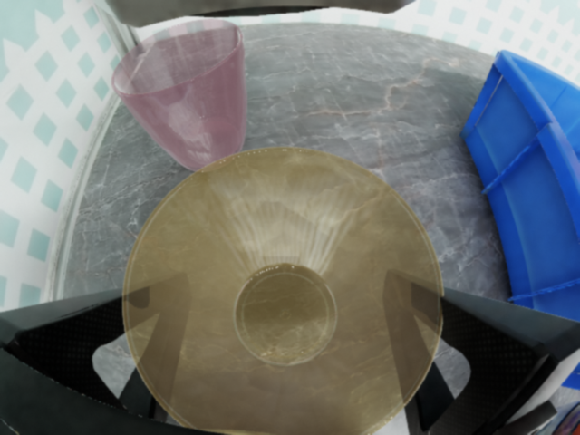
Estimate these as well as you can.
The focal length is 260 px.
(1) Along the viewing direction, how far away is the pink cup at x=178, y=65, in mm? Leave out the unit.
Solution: 160
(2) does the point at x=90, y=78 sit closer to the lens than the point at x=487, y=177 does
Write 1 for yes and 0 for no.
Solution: 0
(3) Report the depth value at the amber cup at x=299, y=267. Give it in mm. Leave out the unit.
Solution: 146
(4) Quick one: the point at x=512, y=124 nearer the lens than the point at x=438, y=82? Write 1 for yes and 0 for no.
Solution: 1
